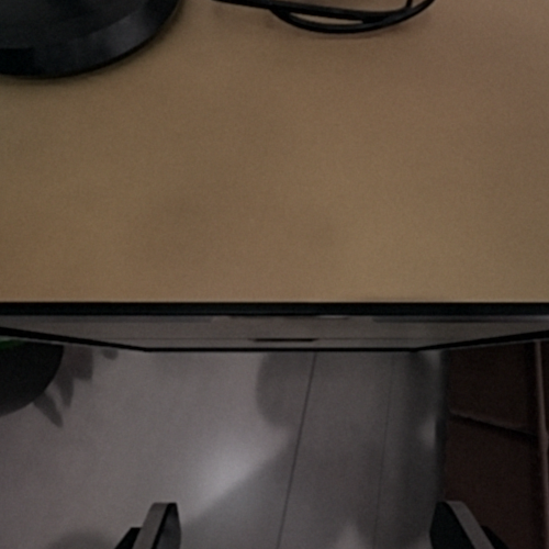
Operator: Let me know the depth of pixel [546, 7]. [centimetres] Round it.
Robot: It's 18 centimetres away.
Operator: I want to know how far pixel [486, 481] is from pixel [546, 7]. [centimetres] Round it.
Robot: Best guess: 46 centimetres.
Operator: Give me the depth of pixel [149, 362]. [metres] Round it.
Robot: Its depth is about 0.46 metres.
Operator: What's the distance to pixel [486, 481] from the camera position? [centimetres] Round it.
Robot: I'd say 30 centimetres.
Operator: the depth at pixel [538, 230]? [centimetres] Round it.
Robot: Looks like 12 centimetres.
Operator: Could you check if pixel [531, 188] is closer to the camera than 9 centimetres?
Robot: No.
